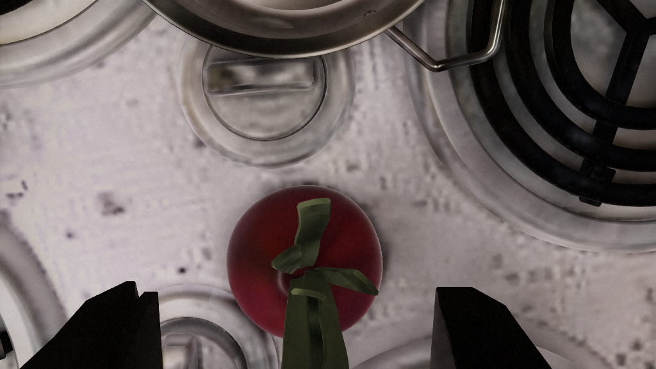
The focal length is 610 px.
> If I want the fingers aimed exactly at point x=28, y=352, how do I shift them without going forward? Answer in a sentence.
Shift it 8.3 centimetres left and 4.9 centimetres down.
> sideways move needed to align with the radish seen at x=321, y=249? Tell me briefly.
0.5 centimetres right, approximately.
> Would moving the gripper 8 centimetres in its pointing direction leave it still before the radish seen at x=321, y=249? Return a boolean.
false
> how far till the fingertips are even with point x=175, y=290
Tell me briefly.
About 5.5 centimetres, forward only.
> Is 20 centimetres more than the distance from the fingertips to point x=217, y=169? Return a boolean.
true
> Point x=175, y=290, left of the hand or right of it? Tell me briefly.
Left, judging by the image.
> Along the gripper's axis, how far is point x=28, y=352 ahead of the jaws? Tell me briefly.
4.0 centimetres more.
